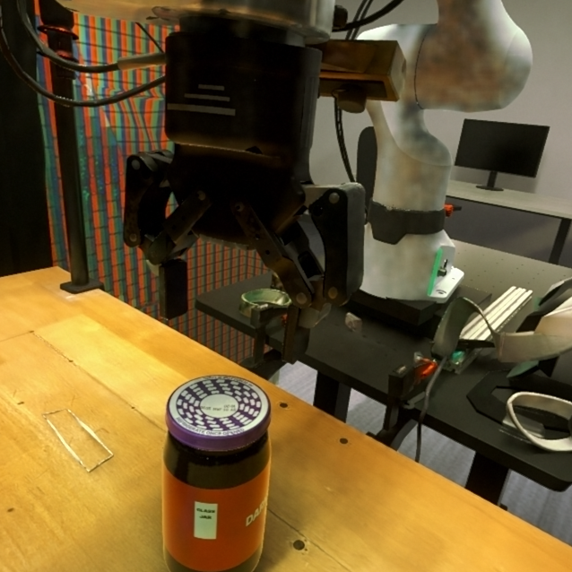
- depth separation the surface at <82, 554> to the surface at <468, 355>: 332 mm
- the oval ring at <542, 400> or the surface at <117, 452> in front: The surface at <117, 452>
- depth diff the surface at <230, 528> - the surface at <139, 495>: -94 mm
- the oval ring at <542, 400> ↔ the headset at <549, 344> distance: 63 mm
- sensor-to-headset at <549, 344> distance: 518 mm
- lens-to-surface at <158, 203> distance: 286 mm
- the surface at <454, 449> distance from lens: 1770 mm
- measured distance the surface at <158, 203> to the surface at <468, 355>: 528 mm
